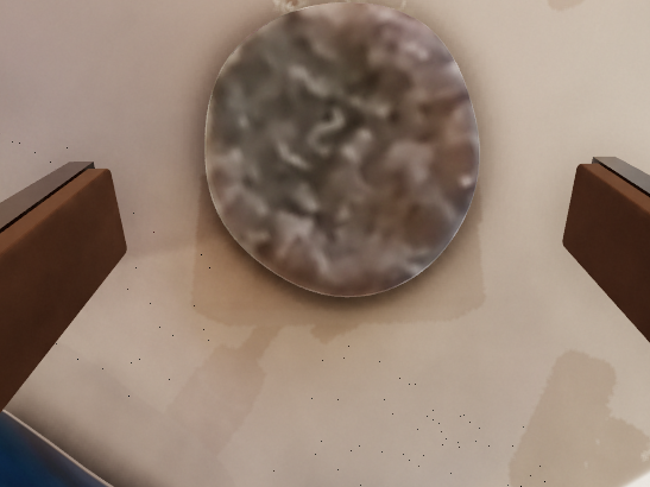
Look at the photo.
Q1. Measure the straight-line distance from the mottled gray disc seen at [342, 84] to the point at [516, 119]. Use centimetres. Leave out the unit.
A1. 4.3

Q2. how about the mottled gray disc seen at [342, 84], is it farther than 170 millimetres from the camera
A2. no

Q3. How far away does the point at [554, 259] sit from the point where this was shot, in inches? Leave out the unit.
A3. 4.7

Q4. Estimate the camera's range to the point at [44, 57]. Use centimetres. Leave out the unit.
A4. 11.7

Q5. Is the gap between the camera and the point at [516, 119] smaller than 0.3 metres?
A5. yes

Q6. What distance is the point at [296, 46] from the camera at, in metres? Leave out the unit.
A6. 0.108

